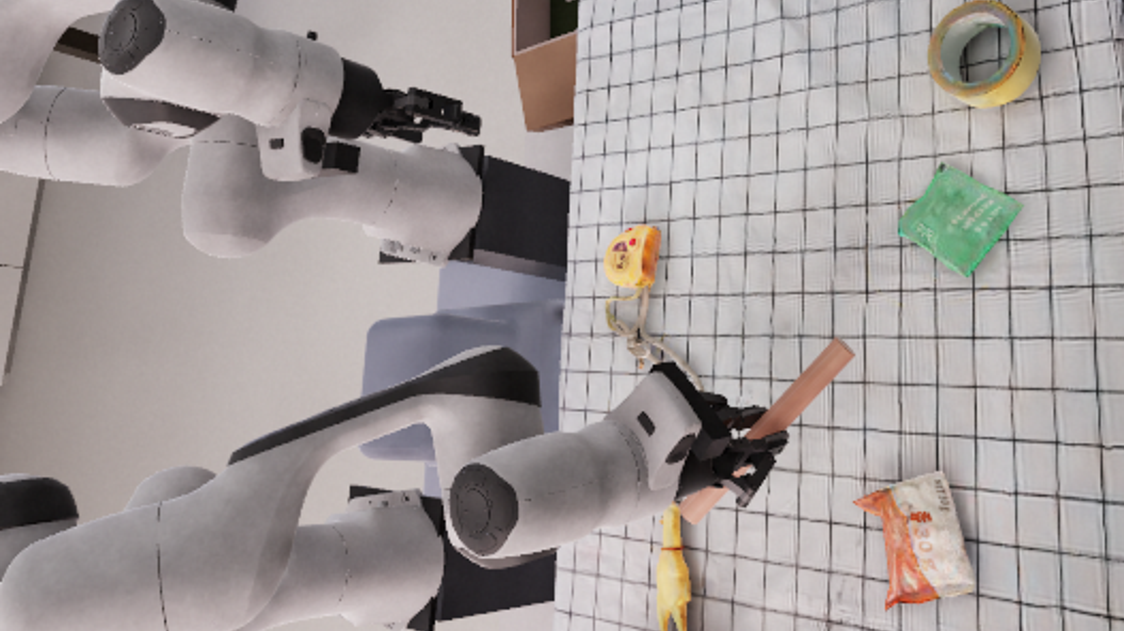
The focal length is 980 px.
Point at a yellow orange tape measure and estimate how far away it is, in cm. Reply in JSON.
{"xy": [634, 269], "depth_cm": 118.7}
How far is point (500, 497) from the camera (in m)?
0.736
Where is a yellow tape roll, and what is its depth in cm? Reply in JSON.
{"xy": [956, 30], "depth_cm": 101.1}
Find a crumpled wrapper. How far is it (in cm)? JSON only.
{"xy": [911, 521], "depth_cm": 93.2}
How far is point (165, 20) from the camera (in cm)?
77.5
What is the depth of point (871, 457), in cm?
100.2
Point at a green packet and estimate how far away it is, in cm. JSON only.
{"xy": [965, 224], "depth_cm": 97.9}
